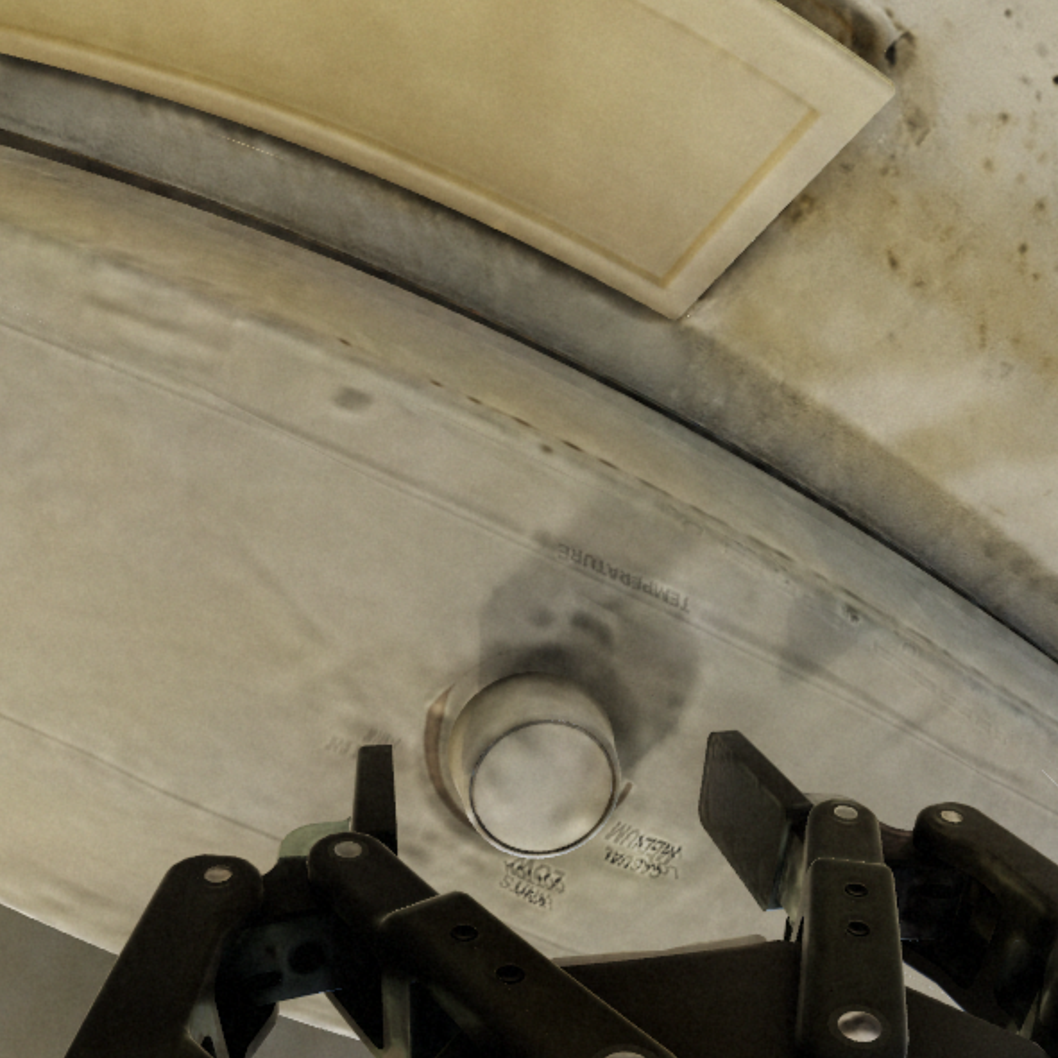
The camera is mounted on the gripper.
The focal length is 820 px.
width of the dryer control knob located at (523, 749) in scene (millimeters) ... 35
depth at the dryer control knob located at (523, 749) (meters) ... 0.167
